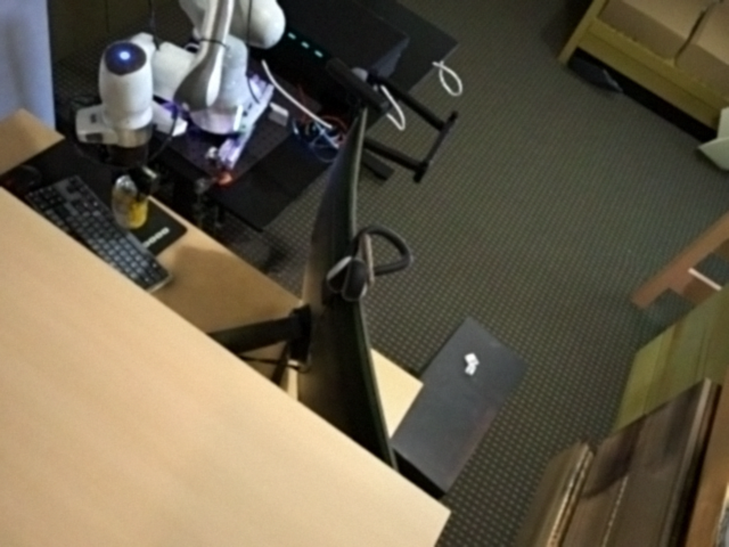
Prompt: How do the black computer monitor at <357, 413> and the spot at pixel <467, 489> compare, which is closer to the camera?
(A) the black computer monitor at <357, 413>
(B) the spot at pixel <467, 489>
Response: A

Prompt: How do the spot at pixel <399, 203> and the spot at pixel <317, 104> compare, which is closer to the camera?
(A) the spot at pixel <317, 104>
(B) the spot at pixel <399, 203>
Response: A

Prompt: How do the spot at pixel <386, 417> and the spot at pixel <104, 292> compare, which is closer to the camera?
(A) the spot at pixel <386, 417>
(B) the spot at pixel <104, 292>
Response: B

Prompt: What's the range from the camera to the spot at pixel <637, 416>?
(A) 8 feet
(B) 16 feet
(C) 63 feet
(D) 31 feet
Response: A

